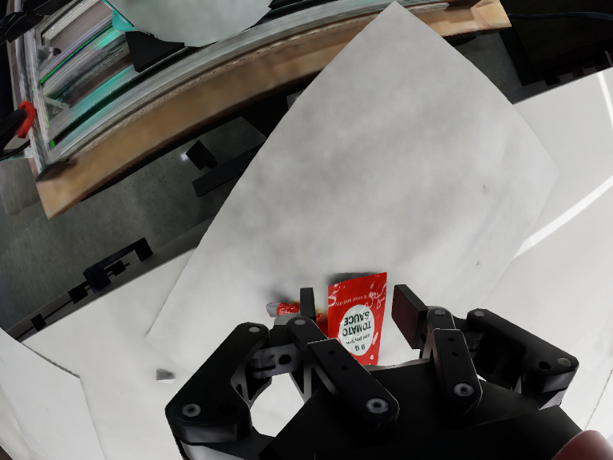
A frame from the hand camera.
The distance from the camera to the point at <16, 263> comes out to 41.1 inches.
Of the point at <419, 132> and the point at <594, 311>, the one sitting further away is the point at <594, 311>.
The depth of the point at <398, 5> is 5.5 inches.
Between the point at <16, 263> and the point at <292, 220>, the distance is 71.2 inches.
